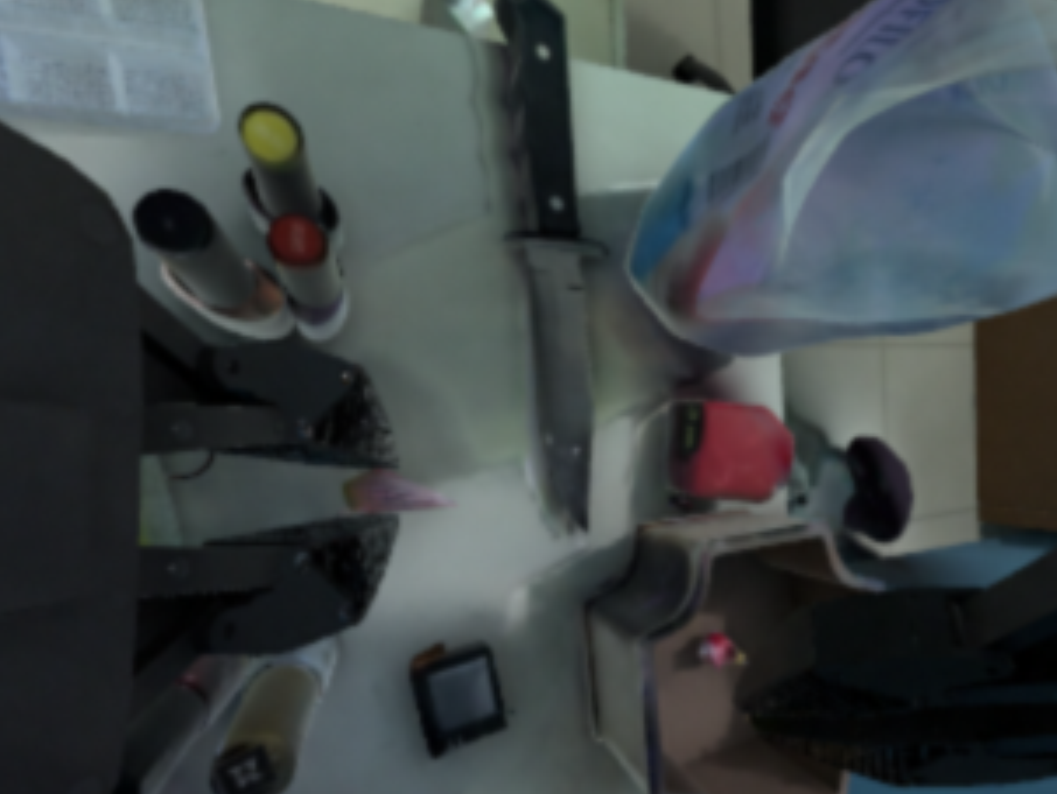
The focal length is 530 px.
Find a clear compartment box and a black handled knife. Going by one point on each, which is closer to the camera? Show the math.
Clear compartment box: at (47, 54), depth ≈ 17.2 cm
Black handled knife: at (530, 29), depth ≈ 22.6 cm
Depths: 17.2 < 22.6
Closer: clear compartment box
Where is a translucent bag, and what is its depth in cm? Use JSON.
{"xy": [810, 229], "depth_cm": 11.2}
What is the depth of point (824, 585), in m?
0.28
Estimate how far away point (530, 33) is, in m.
0.23
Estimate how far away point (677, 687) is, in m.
0.27
